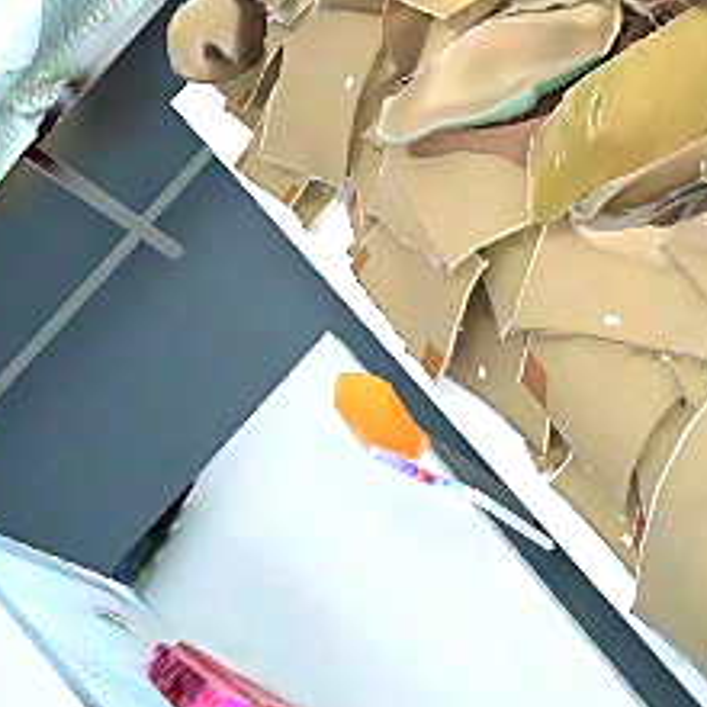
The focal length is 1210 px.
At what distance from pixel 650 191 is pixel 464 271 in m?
0.329

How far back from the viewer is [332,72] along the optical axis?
7.433ft

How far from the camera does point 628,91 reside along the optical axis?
1684mm

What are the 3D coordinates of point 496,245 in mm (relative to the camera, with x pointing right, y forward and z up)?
(215, 1798, 161)

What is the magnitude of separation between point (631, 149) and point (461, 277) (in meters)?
0.321

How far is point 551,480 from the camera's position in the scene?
1766mm

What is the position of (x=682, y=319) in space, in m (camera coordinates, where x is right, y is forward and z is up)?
(0.405, 1.468, 0.041)

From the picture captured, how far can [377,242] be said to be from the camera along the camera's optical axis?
2.065 metres

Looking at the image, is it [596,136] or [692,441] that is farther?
[596,136]

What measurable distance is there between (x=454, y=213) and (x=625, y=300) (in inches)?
13.02

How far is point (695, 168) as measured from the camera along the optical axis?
1.544 m

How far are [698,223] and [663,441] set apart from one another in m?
0.271

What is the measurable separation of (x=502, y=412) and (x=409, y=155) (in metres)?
0.432

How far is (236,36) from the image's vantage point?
8.366ft

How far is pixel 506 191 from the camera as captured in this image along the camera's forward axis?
175.1 cm

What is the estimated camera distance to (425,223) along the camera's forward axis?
5.915 ft

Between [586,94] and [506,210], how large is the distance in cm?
20.5

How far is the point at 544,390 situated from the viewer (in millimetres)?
1685

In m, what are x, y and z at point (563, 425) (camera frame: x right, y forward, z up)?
(0.290, 1.667, -0.098)
